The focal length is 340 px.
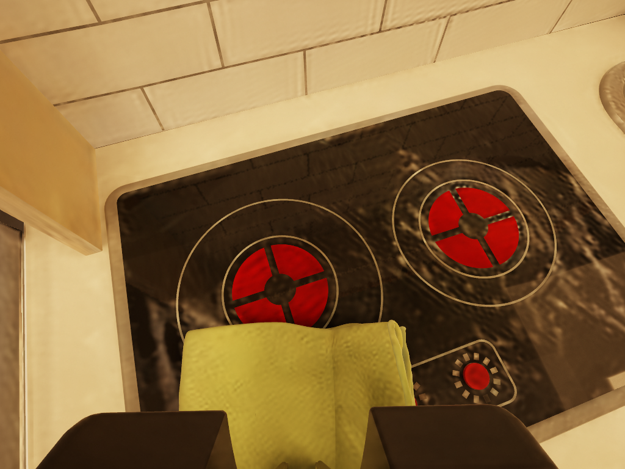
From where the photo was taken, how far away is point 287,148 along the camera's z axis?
214 mm

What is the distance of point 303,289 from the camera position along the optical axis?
0.177m

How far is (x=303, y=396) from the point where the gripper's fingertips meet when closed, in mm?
27

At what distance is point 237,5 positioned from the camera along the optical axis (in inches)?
6.71

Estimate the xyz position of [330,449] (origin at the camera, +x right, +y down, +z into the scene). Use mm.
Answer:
(8, 90, 141)

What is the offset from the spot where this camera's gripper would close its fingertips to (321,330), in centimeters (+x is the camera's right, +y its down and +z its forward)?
(0.8, -5.1, 1.9)

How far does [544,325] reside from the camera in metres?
0.170

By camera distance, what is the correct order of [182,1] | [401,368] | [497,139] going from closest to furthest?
[401,368] < [182,1] < [497,139]

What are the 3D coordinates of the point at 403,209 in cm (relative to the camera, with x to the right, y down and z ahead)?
(5.3, -1.4, 19.6)

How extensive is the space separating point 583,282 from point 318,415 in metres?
0.154

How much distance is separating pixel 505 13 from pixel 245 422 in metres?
0.294

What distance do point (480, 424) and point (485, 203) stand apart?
0.589 ft

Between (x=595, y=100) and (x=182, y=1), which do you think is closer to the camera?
(x=182, y=1)

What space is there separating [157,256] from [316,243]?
0.087m

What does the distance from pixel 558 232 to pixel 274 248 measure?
160 mm

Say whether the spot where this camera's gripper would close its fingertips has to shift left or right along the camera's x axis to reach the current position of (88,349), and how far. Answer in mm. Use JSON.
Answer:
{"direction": "left", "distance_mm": 108}

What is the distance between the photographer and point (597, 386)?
0.159 metres

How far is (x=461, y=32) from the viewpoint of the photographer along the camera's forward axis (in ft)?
0.764

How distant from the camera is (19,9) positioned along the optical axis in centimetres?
14.3

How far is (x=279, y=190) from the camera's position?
0.202 m

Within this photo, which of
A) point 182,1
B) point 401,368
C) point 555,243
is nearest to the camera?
point 401,368

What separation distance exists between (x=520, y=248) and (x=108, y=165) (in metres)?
0.250

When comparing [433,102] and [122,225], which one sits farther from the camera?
[433,102]

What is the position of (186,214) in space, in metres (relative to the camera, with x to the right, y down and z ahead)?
(-0.073, -0.012, 0.196)

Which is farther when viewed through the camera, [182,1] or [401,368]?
[182,1]

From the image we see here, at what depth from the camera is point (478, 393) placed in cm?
15.8

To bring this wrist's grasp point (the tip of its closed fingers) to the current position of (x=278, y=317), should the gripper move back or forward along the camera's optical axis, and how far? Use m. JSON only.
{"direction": "forward", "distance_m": 0.036}
